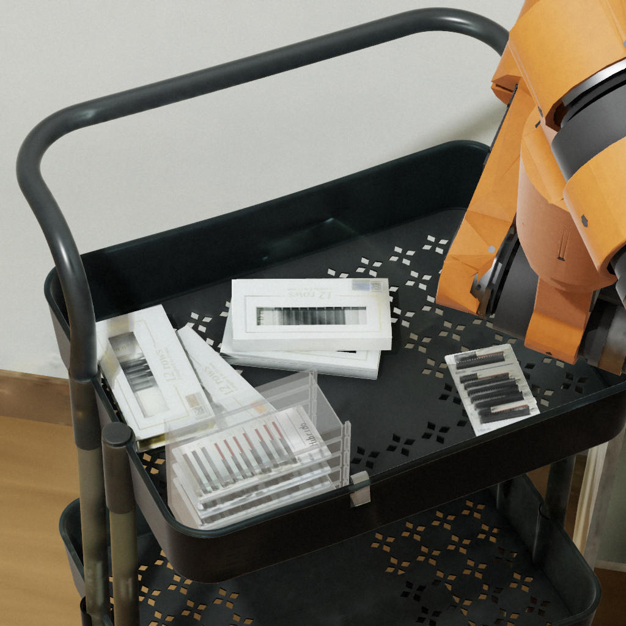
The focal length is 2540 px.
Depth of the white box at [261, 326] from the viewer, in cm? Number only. 186
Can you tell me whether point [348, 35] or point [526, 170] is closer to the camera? point [526, 170]
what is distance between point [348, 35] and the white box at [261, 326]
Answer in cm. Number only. 22
